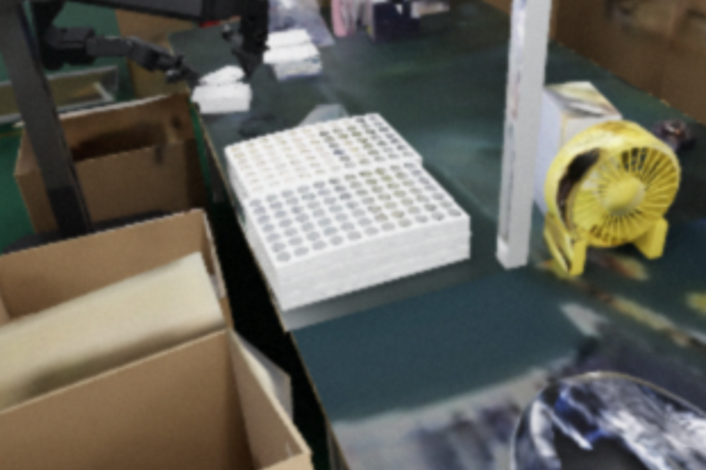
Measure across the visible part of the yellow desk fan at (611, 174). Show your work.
True size ≈ 24.3 cm
Opposite edges: (609, 246), (614, 120)
Apparent size = √((614 - 609)² + (246 - 120)²) = 126 px
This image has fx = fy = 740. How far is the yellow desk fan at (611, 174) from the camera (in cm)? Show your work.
Depth = focal length · true size / apparent size = 740 · 24.3 / 126 = 142.7 cm
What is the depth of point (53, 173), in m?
2.145
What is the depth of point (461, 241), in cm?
148.5
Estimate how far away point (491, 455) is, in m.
1.103
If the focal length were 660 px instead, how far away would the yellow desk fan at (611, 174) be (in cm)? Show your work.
Depth = focal length · true size / apparent size = 660 · 24.3 / 126 = 127.3 cm
